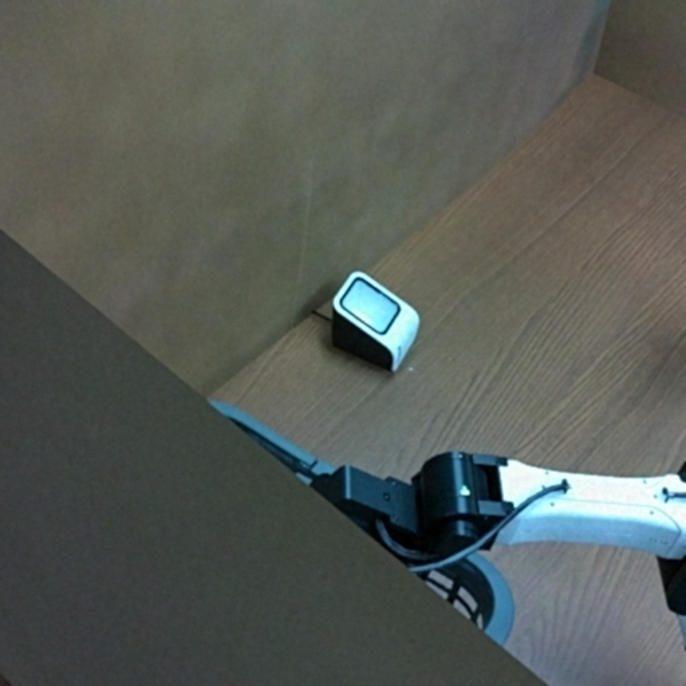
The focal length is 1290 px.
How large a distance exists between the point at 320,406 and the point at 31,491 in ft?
2.422

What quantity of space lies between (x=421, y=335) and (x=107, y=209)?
2.118 ft

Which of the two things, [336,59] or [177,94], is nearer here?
[177,94]

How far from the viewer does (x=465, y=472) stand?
1124 millimetres

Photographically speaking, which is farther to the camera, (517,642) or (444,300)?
(444,300)

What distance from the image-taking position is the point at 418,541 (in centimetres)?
112.7

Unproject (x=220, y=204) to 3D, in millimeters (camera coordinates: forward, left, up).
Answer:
(1546, 147, 166)

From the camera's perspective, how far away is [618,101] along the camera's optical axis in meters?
2.326

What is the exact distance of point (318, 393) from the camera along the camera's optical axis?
1.792m

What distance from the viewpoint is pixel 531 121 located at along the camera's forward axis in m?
2.207

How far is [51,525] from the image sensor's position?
1.085m

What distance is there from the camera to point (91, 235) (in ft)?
4.487

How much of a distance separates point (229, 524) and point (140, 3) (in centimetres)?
61.8

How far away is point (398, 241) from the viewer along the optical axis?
6.571ft

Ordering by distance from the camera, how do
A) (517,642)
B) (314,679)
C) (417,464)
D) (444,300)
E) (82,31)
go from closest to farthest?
(314,679)
(82,31)
(517,642)
(417,464)
(444,300)

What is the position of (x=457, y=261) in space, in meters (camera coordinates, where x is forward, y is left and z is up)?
(1.999, -0.177, 0.126)

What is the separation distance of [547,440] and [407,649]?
1049 millimetres
